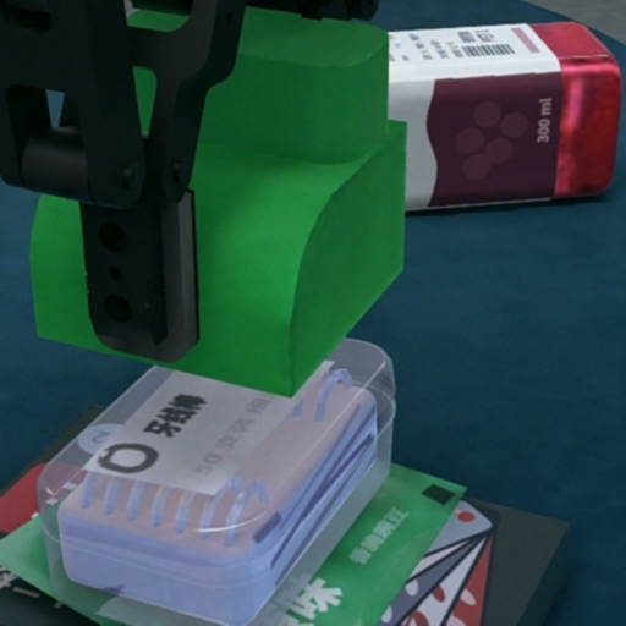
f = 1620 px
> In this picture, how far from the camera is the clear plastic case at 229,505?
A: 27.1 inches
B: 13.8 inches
B: 13.8 inches
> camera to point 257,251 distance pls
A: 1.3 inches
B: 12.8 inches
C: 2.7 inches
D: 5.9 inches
B: 12.8 inches
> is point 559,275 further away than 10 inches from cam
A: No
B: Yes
B: Yes
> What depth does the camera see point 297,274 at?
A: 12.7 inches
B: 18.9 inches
A: 12.7 inches
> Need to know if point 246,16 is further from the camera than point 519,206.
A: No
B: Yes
A: No
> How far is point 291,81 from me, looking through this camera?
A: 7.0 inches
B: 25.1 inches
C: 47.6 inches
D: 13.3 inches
D: 13.3 inches
